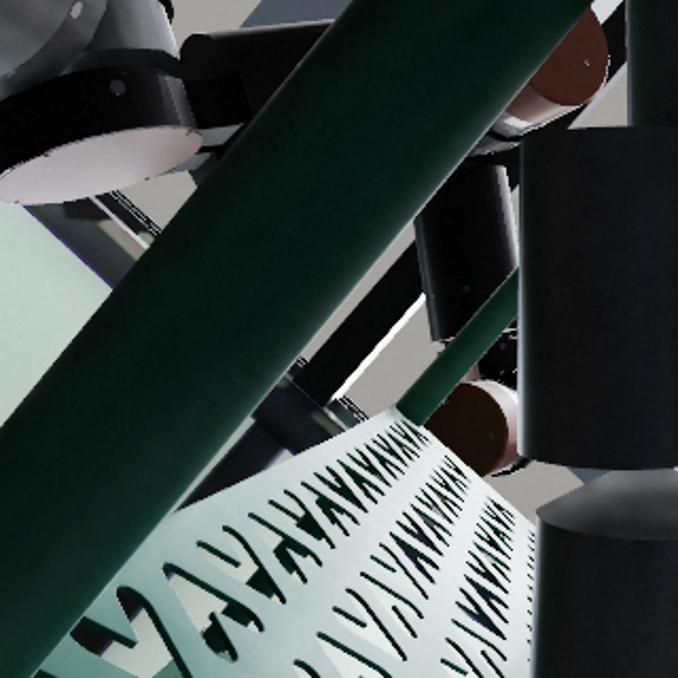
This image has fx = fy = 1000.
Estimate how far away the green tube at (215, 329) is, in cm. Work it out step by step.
Actual span ≈ 1.9 cm
Edges: (135, 262), (277, 381)
Span in pixels = √((277 - 135)² + (381 - 262)²) = 185 px
Depth = focal length × actual span / span in pixels = 1000 × 1.9 / 185 = 10.3 cm
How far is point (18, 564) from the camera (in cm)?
9.8
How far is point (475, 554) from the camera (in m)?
0.431
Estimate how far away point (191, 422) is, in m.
0.100
